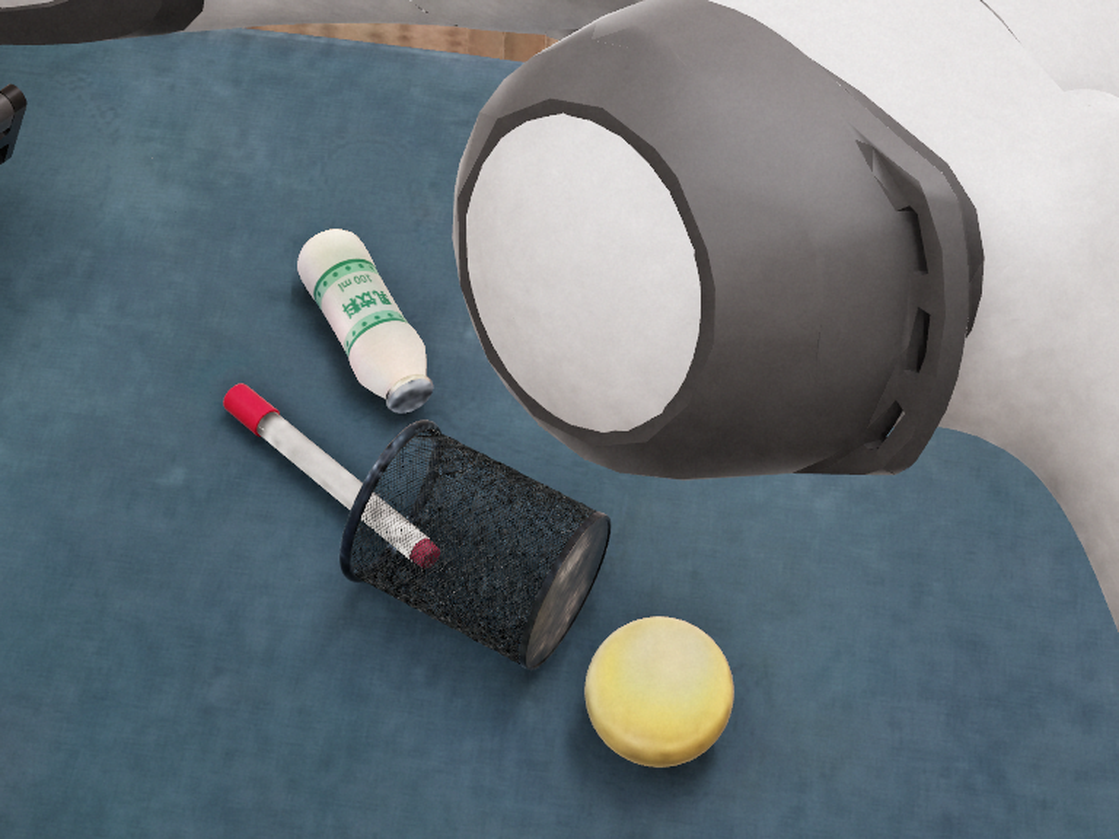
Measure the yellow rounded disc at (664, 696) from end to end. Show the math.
True size ≈ 6.5 cm
Endpoints: (606, 638), (712, 744)
Apparent size = √((712 - 606)² + (744 - 638)²) = 150 px
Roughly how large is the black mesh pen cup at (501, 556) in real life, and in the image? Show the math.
True size ≈ 12.2 cm
Endpoints: (361, 486), (587, 599)
Apparent size = √((587 - 361)² + (599 - 486)²) = 253 px
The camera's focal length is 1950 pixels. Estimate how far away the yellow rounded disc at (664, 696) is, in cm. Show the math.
Depth = focal length · true size / apparent size = 1950 · 6.5 / 150 = 84.5 cm
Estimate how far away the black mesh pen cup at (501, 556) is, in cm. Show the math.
Depth = focal length · true size / apparent size = 1950 · 12.2 / 253 = 94.0 cm
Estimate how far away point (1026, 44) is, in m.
0.431
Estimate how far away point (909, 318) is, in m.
0.382
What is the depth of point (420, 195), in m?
1.094
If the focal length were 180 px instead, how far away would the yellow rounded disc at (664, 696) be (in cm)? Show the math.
Depth = focal length · true size / apparent size = 180 · 6.5 / 150 = 7.8 cm
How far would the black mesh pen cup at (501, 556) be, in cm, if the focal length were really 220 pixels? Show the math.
Depth = focal length · true size / apparent size = 220 · 12.2 / 253 = 10.6 cm
